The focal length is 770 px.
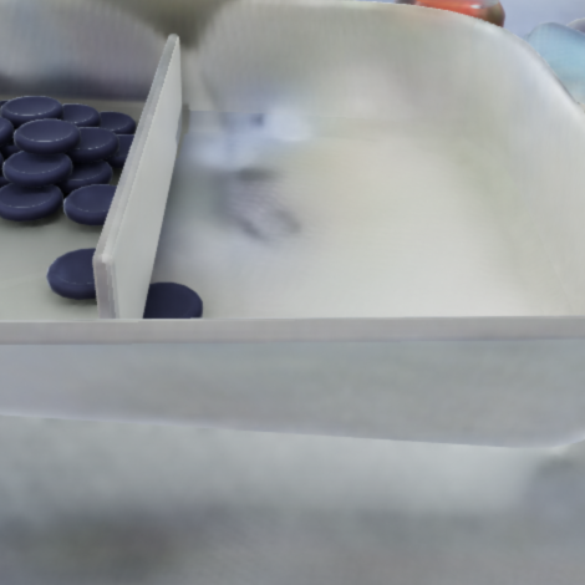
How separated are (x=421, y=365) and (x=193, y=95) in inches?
5.25

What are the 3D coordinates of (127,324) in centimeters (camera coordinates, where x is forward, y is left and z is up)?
(10.3, 2.1, -0.4)

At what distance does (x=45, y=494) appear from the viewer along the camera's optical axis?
0.219 metres

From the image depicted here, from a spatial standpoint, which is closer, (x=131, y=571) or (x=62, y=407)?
(x=62, y=407)

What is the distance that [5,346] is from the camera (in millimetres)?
106

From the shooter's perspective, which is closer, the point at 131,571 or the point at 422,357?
the point at 422,357

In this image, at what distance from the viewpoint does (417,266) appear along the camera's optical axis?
166mm

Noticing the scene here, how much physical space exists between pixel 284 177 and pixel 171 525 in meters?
0.098

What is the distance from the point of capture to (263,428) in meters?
0.123

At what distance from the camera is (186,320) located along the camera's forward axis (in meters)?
0.104

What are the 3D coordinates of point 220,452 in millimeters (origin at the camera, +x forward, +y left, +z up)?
(233, 21, -47)

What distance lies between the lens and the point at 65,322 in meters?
0.103

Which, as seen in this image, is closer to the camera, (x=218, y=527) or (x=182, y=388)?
(x=182, y=388)

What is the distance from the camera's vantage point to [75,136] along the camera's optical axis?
0.185 metres

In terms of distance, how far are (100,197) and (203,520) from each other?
92mm

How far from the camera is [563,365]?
0.357 feet
